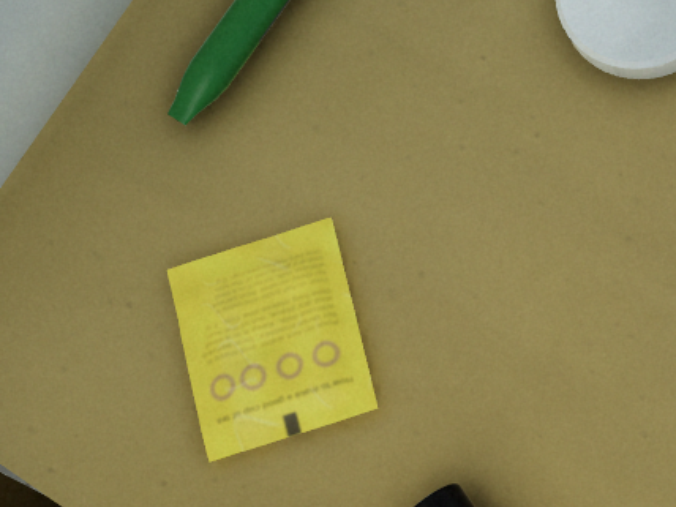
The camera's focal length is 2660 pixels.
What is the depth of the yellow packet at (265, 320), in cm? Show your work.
True span ~ 7.5 cm
Edge pixels: (246, 245), (294, 435)
Span in the image = sqrt((294 - 246)**2 + (435 - 245)**2) = 196 px
Distance = focal length * true span / span in the image = 2660 * 7.5 / 196 = 101.8 cm
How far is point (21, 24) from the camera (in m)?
0.97
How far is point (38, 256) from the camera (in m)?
1.00
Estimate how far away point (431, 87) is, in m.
0.99
